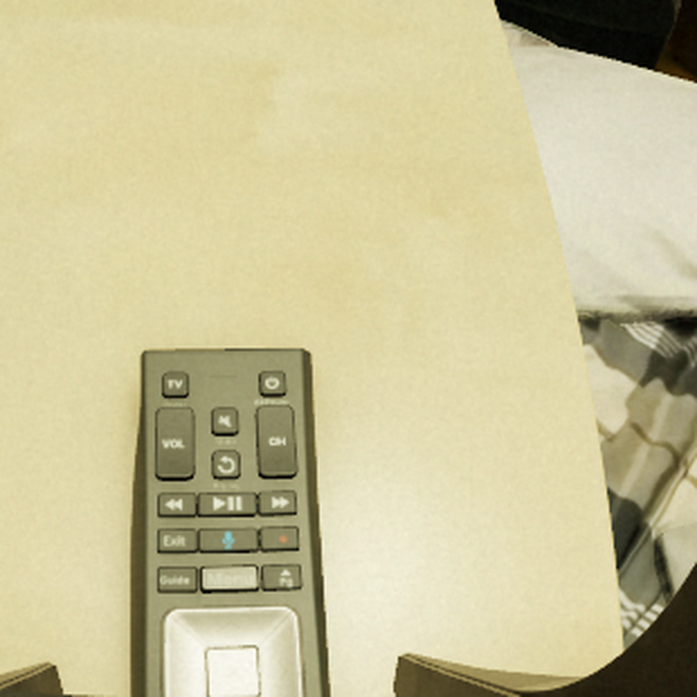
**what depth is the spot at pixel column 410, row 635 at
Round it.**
8 inches

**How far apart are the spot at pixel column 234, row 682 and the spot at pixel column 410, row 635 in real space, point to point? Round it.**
2 inches

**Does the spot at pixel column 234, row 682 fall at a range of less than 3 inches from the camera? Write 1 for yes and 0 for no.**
0

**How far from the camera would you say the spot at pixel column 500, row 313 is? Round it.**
10 inches

